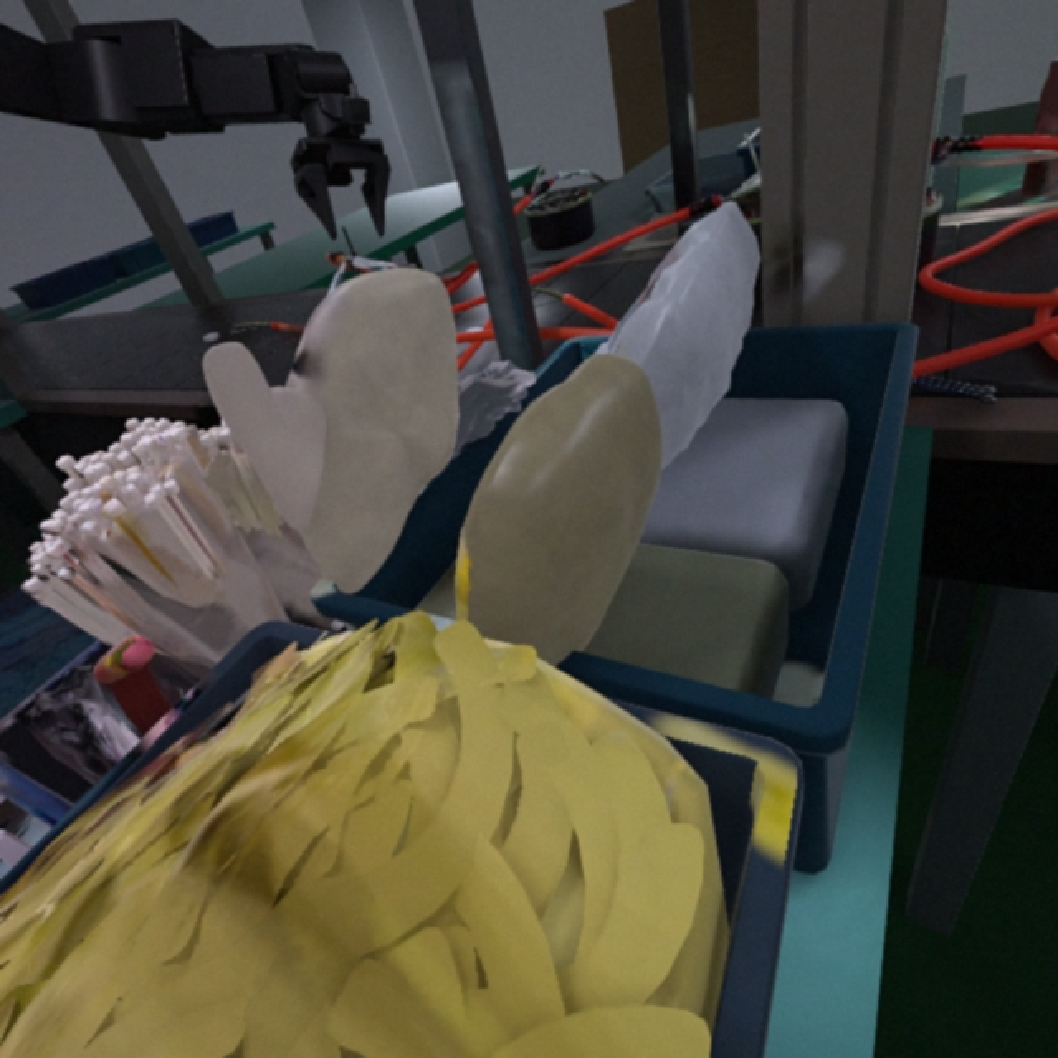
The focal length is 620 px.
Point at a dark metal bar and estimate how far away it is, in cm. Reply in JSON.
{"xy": [516, 343], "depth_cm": 53.9}
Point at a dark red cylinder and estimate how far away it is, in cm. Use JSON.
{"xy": [138, 691], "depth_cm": 23.8}
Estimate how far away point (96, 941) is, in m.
0.120
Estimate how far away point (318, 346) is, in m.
0.253
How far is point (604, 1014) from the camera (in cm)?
11.2
